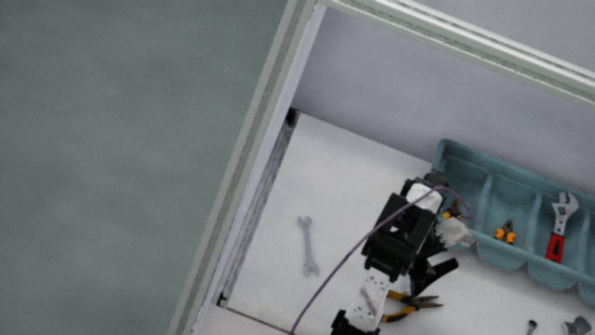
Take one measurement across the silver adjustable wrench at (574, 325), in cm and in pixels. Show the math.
Actual size ~ 6.8 cm
Edge pixels: (560, 325), (591, 325)
Size in the image = 591 - 560 = 31 px
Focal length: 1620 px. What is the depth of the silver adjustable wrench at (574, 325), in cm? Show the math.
Depth = focal length * actual size / size in the image = 1620 * 6.8 / 31 = 355.4 cm
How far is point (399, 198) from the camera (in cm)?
293.5
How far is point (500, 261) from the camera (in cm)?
356.0
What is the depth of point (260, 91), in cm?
251.5
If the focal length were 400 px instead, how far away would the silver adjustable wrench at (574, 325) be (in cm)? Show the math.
Depth = focal length * actual size / size in the image = 400 * 6.8 / 31 = 87.7 cm
